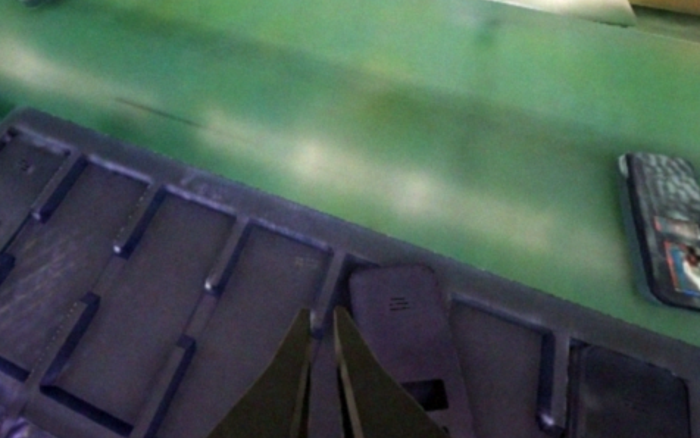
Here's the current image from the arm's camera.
The dark phone at (x=665, y=188) is how far from the spot at (x=640, y=307)?
(A) 8 in (B) 4 in (C) 2 in (D) 5 in
(B)
The spot at (x=686, y=125) is how far from the spot at (x=450, y=175)?
(A) 4 in (B) 2 in (C) 1 in (D) 8 in
(D)
The spot at (x=2, y=409) is how far from the spot at (x=390, y=19)?
(A) 11 in (B) 16 in
(B)
The spot at (x=161, y=426) is how far from the spot at (x=240, y=191)?
(A) 3 in (B) 2 in (C) 5 in
(C)
what depth is the dark phone at (x=665, y=188) at
(A) 11 in (B) 3 in (C) 5 in
(A)
Of the spot at (x=390, y=19) and the spot at (x=240, y=191), which sits deeper in the scene?
(A) the spot at (x=240, y=191) (B) the spot at (x=390, y=19)
(B)
What's the distance to the spot at (x=450, y=175) from the camera position?
(A) 21 in (B) 11 in (C) 76 in (D) 39 in
(B)
Estimate how far from the lens the spot at (x=2, y=409) is.
(A) 3 in (B) 6 in
(B)
